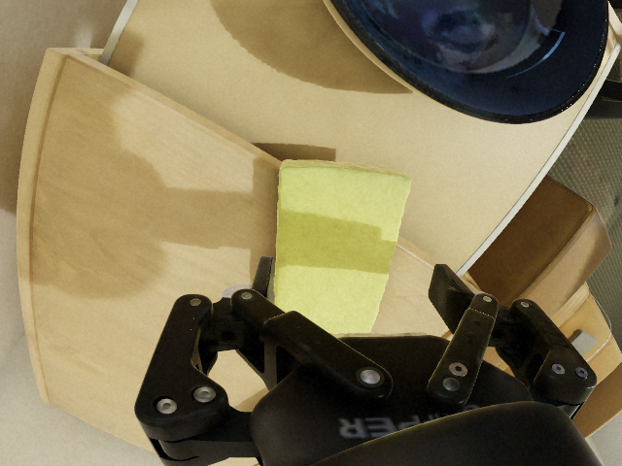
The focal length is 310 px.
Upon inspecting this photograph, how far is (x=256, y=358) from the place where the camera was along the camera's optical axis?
10.9 cm

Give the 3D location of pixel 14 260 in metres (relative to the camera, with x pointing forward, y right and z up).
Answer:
(0.305, -0.446, -0.042)

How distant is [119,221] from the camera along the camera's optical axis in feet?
0.59

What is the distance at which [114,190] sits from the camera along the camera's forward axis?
171mm

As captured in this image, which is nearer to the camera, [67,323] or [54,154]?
[54,154]

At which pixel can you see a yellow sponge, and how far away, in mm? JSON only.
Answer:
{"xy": [326, 206], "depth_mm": 162}

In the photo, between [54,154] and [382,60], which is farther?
[54,154]

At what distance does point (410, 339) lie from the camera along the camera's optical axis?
0.09 metres

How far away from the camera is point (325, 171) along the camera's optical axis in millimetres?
155

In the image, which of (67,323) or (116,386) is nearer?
(67,323)

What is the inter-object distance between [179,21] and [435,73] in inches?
6.61

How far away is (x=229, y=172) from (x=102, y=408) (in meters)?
0.41

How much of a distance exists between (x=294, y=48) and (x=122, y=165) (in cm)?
13.1

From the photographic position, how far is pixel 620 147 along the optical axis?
2.805 ft

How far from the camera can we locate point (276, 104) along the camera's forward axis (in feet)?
0.61

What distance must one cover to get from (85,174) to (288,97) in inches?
5.75

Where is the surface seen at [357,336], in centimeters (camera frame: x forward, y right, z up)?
(9.6, 1.5, -3.4)

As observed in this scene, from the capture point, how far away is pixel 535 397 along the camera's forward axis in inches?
2.77
